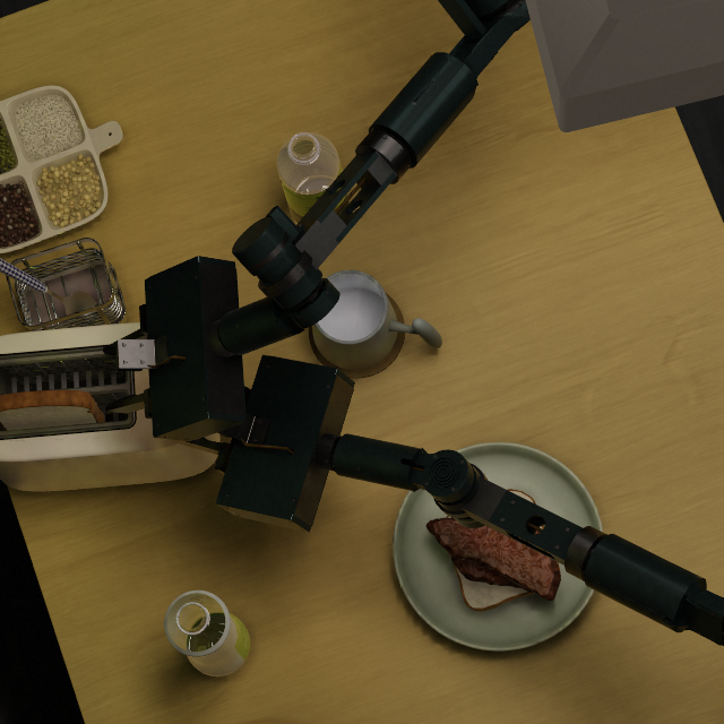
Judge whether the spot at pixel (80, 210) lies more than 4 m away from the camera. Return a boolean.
false
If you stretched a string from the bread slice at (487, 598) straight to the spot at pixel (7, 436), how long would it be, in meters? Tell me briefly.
About 0.50 m, straight-line.
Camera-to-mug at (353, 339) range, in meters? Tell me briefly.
2.58 m from the camera.
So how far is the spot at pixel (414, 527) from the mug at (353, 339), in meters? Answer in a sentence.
The distance is about 0.21 m.
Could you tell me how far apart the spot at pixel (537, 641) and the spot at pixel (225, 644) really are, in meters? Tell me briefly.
About 0.32 m.
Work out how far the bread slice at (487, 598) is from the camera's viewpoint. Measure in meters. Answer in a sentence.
It's roughly 2.49 m from the lens.
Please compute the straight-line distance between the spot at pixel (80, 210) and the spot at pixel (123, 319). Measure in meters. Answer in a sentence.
They're about 0.13 m apart.
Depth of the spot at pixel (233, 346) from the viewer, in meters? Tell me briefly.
Looks like 2.20 m.
